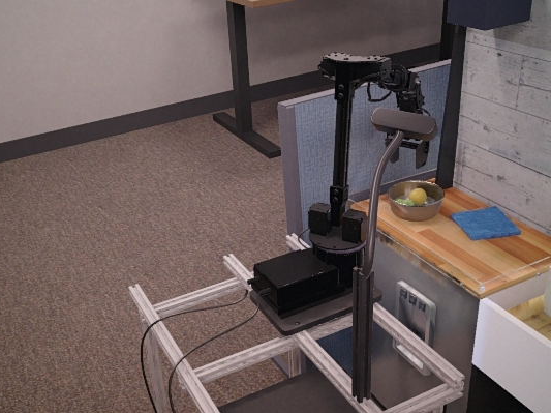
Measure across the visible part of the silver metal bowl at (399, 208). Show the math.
Actual size: about 10.5 cm
Edges: (389, 200), (442, 200)
Apparent size = 442 - 389 = 53 px
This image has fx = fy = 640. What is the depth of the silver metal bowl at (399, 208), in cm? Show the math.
Distance from the camera = focal length * actual size / apparent size = 640 * 10.5 / 53 = 126.8 cm
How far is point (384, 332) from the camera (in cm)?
146.1
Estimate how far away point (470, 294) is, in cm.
115.0
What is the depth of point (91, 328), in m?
1.97
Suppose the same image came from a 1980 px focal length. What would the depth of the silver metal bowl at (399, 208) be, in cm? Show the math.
Distance from the camera = focal length * actual size / apparent size = 1980 * 10.5 / 53 = 392.3 cm
